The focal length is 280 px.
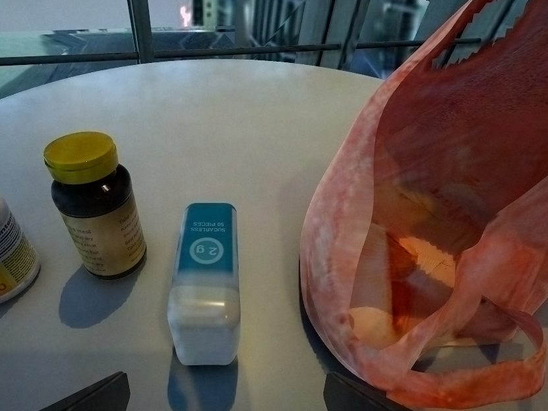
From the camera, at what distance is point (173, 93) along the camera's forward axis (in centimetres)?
50.2

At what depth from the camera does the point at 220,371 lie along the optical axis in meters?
0.178

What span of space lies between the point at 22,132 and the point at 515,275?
545mm

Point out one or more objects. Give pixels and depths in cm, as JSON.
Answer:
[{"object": "pinkish-red plastic bag", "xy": [496, 138], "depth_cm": 31.0}, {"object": "yellow capped dark bottle", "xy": [99, 205], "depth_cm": 15.8}]

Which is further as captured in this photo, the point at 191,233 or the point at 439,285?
the point at 439,285

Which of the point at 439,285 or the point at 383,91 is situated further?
the point at 439,285

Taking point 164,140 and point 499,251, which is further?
point 164,140

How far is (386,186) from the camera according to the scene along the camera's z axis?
1.153ft

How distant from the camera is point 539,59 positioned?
0.770ft

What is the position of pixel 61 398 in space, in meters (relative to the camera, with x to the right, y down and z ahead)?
(-0.124, 0.111, 0.149)

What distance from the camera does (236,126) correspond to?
0.429m

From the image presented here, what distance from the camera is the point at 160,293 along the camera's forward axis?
0.679 ft

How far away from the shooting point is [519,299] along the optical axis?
0.728 ft

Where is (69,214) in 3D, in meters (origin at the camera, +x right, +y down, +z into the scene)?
(-0.127, 0.005, 0.156)

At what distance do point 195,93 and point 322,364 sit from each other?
1.592 feet

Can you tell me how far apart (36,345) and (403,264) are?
11.12 inches

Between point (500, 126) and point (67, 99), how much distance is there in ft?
1.951

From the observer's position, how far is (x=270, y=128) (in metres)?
0.436
